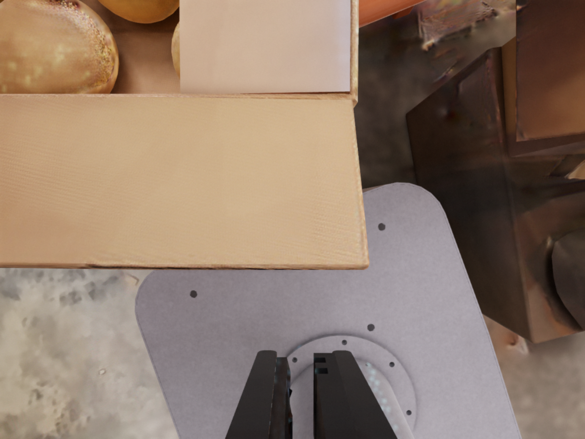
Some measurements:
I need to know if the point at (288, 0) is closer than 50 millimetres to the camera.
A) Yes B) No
B) No
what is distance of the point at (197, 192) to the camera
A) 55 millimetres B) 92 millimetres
B) 92 millimetres
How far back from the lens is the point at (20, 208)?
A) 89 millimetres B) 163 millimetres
A) 89 millimetres
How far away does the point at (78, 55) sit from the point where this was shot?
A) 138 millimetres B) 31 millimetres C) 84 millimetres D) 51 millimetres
A) 138 millimetres
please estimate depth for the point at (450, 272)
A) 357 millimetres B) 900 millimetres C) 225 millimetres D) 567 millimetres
D) 567 millimetres
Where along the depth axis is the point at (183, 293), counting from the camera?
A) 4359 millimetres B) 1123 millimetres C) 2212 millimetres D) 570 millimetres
D) 570 millimetres
